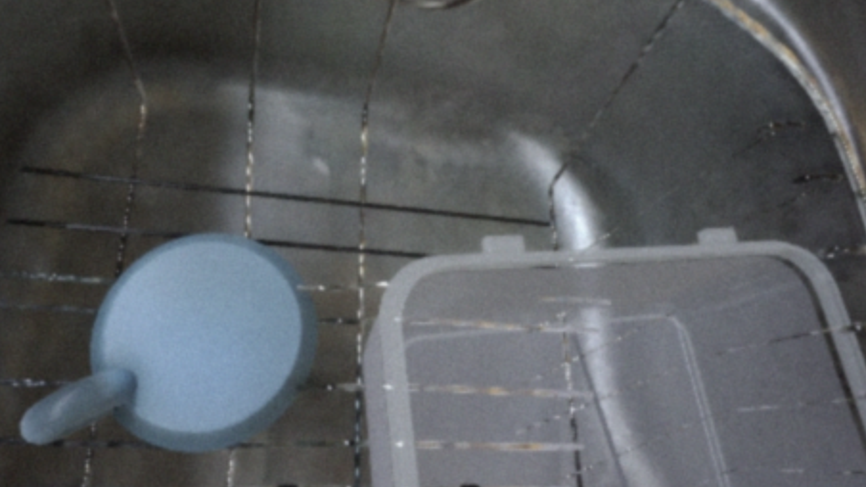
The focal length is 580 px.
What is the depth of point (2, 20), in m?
0.243
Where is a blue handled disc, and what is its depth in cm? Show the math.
Location: (188, 347)
Edges: (166, 448), (176, 239)
Size in pixels = sqrt((176 - 166)^2 + (448 - 239)^2) = 209 px
Physical size: about 7.5 cm
Depth = focal length * physical size / size in pixels = 580 * 7.5 / 209 = 20.8 cm
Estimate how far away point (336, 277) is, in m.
0.347
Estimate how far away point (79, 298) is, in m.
0.301
